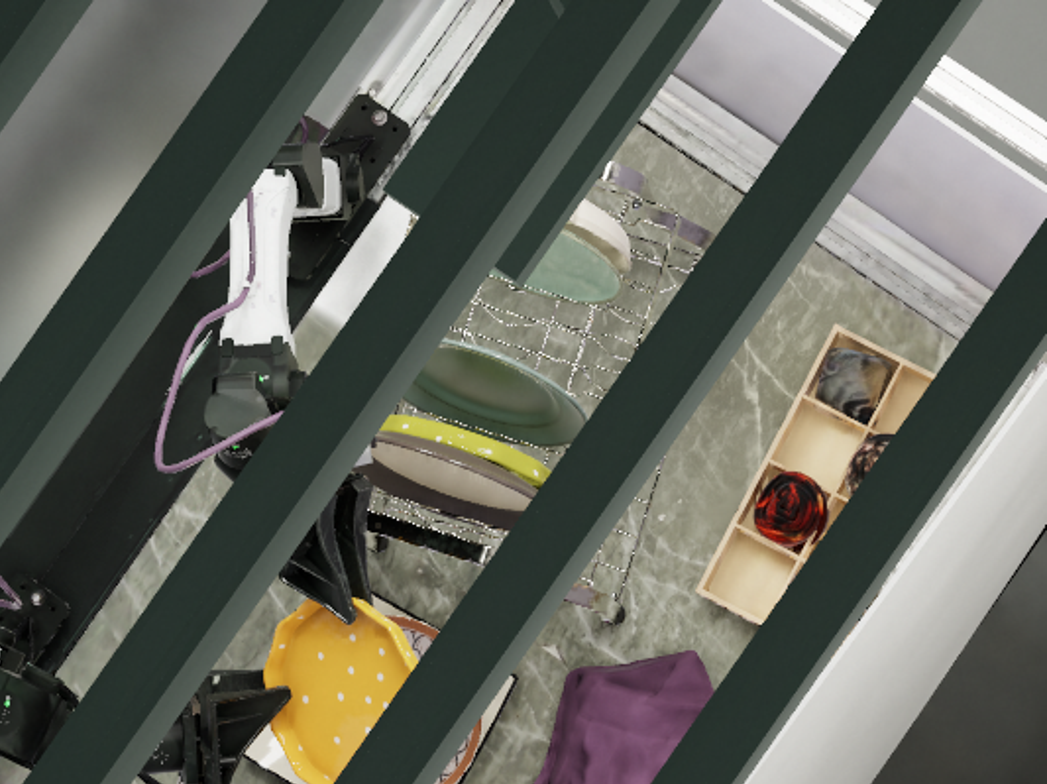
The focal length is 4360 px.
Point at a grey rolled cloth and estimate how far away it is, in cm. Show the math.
Position in the image: (857, 399)
Endpoints: (837, 410), (866, 353)
Apparent span = √((866 − 837)² + (410 − 353)²) = 64 px
Actual span ≈ 6.5 cm
Distance = focal length × actual span / apparent span = 4360 × 6.5 / 64 = 442.8 cm
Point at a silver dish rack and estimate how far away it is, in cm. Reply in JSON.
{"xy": [657, 217], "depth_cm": 428.6}
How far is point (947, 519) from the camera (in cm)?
363.1
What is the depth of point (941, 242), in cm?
440.1
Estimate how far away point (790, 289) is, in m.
4.500
